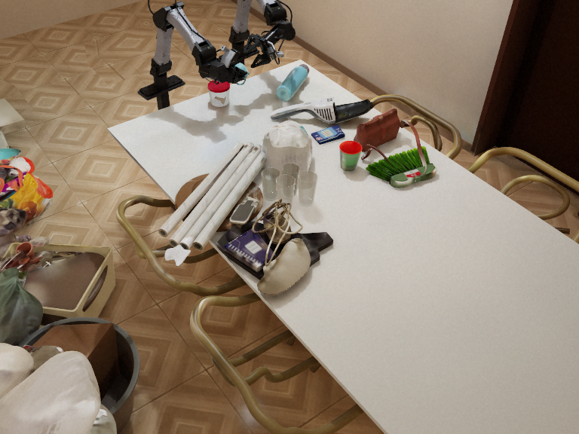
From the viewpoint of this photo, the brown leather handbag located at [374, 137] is 2.49 metres away.
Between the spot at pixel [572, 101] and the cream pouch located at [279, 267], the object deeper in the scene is the spot at pixel [572, 101].
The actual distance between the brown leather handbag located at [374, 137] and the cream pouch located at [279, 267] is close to 0.78 metres.
